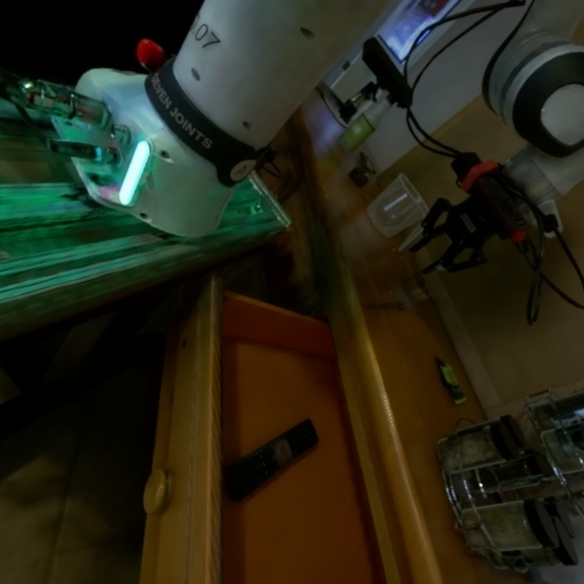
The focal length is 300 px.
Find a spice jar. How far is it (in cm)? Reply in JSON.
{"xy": [531, 526], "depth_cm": 32.5}
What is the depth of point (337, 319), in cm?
59.1
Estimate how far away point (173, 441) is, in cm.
37.0
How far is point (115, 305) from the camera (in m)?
0.39
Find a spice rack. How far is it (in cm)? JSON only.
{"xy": [456, 486], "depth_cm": 41.8}
